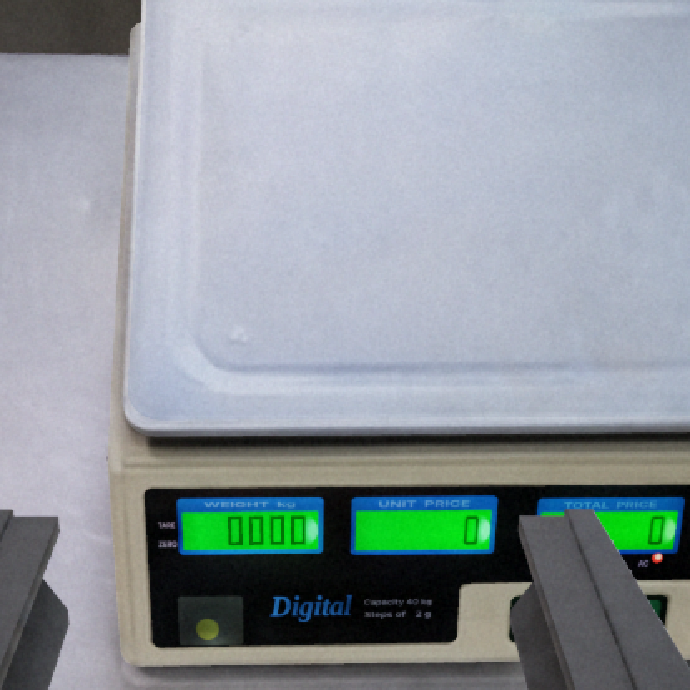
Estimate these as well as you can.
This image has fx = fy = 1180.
From the lens, point (x=266, y=39) is about fifty-six centimetres away.
In this image, point (x=9, y=271) is behind point (x=155, y=434) by roughly fourteen centimetres.
Measured point to point, point (x=552, y=436) and point (x=155, y=434) are seventeen centimetres apart.
From where the picture was taken, point (x=552, y=436) is about fifty centimetres away.
